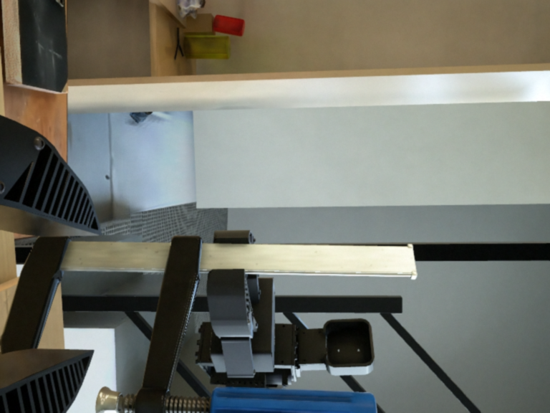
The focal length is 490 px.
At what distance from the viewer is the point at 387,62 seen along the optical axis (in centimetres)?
165.4

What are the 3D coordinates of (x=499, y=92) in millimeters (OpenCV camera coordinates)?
(670, -339, 1463)

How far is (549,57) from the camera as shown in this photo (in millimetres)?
1610

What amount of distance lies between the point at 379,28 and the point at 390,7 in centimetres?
7.6

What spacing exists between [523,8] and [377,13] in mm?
473

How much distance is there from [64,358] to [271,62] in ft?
5.34

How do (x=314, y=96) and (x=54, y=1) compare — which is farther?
(x=314, y=96)

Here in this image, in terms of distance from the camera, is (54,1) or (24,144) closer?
(24,144)

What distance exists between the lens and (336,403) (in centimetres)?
29.1

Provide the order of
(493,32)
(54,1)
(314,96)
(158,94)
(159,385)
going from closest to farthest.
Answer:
(159,385) < (54,1) < (158,94) < (314,96) < (493,32)

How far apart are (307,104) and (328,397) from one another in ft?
4.69

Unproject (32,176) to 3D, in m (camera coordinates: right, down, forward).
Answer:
(-0.070, -0.009, 0.141)

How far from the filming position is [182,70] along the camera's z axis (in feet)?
5.01

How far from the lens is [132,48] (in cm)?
172.4

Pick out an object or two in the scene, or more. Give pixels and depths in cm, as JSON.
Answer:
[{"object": "red container", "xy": [237, 25], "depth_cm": 153.1}, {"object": "yellow-green container", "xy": [221, 51], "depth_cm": 153.8}, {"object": "clamp", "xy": [27, 299], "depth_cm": 33.7}, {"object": "black board", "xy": [23, 34], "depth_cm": 53.0}]

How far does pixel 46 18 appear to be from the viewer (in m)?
0.57

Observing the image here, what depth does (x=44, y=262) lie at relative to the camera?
1.157 ft

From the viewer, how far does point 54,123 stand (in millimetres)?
638
